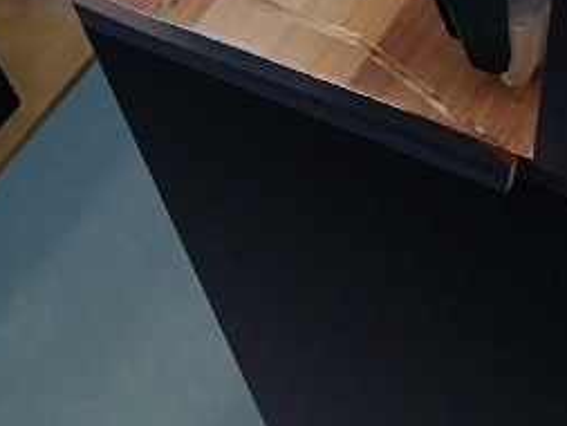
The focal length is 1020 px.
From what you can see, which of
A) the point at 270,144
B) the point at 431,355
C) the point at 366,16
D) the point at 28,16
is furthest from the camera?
the point at 28,16

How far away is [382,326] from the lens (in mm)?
475

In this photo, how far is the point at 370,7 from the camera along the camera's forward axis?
0.34 meters

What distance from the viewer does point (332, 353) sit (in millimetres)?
551

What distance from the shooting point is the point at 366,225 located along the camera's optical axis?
0.40m

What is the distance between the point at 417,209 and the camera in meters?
0.36

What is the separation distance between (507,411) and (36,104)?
1.608 ft

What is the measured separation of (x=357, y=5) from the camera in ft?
1.11

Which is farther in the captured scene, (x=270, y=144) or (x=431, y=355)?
(x=431, y=355)

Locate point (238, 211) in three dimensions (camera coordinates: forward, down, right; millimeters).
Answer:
(461, -1, -20)

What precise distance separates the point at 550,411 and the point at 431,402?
0.09 m

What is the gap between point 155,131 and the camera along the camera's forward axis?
0.44 meters

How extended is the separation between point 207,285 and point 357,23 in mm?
281

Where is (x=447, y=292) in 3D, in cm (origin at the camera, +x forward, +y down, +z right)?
(40.3, 3.1, 6.4)

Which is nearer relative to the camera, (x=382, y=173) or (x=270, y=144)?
(x=382, y=173)

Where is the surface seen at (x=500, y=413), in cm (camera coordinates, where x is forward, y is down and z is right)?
(47.9, 9.2, 10.0)

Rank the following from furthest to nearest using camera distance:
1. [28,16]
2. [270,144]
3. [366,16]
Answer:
[28,16] → [270,144] → [366,16]

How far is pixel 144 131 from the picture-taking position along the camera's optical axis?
447 mm

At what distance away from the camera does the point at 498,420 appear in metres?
0.49

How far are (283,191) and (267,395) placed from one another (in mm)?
333

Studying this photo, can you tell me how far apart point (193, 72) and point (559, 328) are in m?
0.16

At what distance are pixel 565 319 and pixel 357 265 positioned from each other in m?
0.10
